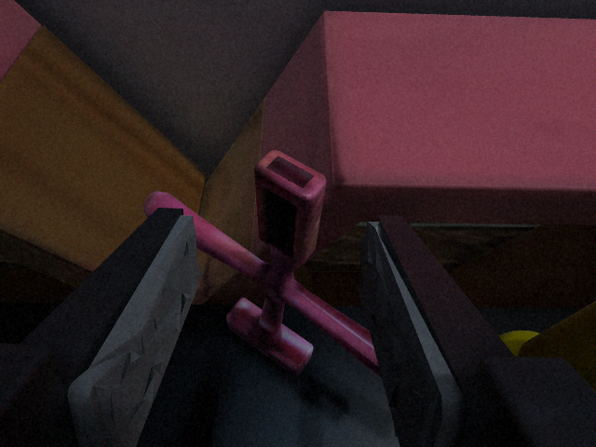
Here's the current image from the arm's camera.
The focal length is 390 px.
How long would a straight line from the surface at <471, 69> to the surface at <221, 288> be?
12.7 centimeters
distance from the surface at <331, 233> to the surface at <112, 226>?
10.2 centimeters
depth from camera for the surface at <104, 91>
18.7 centimeters
